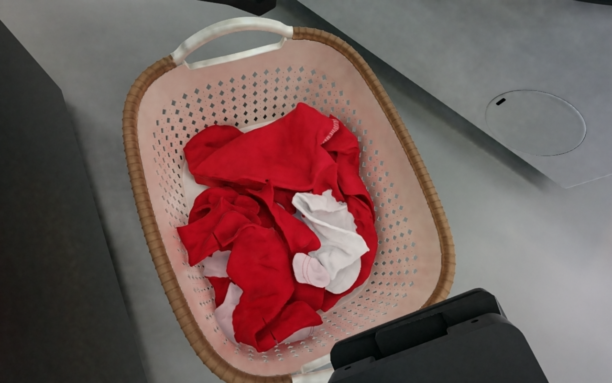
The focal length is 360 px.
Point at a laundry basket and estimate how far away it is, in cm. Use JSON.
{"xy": [425, 233], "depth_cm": 32.9}
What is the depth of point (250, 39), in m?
0.51
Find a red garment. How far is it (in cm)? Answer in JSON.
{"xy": [270, 246], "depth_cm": 33.9}
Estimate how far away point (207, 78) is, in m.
0.35
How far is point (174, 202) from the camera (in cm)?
37.0
